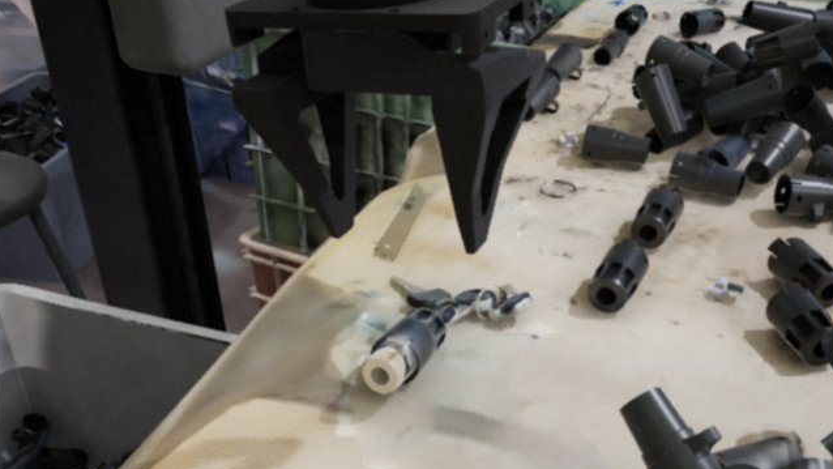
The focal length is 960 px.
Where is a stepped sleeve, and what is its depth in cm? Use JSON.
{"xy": [807, 190], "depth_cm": 58.3}
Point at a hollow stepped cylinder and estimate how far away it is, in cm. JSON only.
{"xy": [609, 50], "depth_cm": 84.6}
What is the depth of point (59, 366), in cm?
94.4
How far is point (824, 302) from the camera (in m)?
0.510
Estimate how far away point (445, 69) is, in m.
0.326
